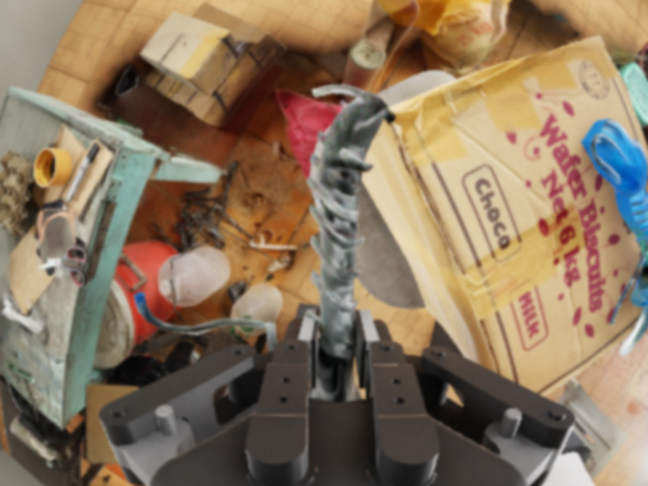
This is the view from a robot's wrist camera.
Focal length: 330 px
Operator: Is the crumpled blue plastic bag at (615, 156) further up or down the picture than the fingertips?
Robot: up
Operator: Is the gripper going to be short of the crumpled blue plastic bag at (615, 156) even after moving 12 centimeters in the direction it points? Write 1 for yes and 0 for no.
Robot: 0
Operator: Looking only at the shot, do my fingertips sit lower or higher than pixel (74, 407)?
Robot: higher
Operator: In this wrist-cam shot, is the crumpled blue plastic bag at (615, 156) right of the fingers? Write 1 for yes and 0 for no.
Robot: 1
